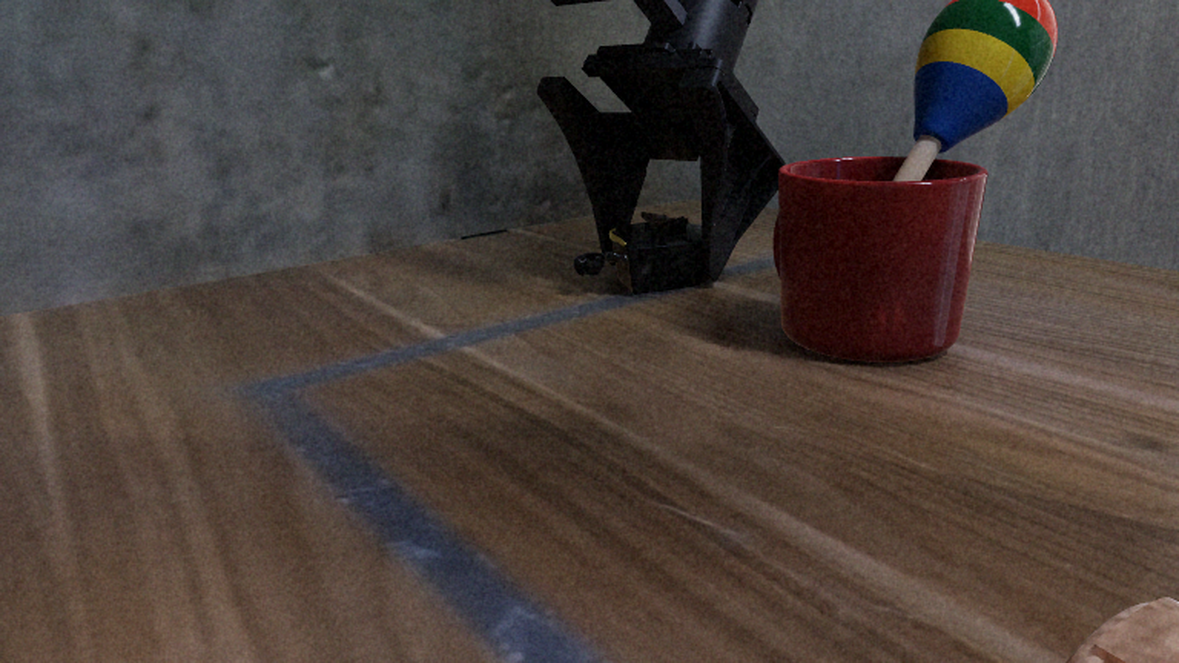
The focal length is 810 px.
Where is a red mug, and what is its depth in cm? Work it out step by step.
Position in the image: (855, 284)
Opposite edges: (773, 249), (971, 266)
Size in the image = √((971 − 773)² + (266 − 249)²) = 199 px
Actual size ≈ 8.5 cm
Depth = focal length × actual size / size in the image = 810 × 8.5 / 199 = 34.6 cm
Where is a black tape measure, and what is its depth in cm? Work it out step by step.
Position in the image: (679, 244)
Opposite edges: (572, 263), (702, 244)
Size in the image = √((702 − 572)² + (263 − 244)²) = 131 px
Actual size ≈ 7.7 cm
Depth = focal length × actual size / size in the image = 810 × 7.7 / 131 = 47.6 cm
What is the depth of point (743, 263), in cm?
54.1
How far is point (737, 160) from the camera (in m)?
0.47
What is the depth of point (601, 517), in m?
0.25
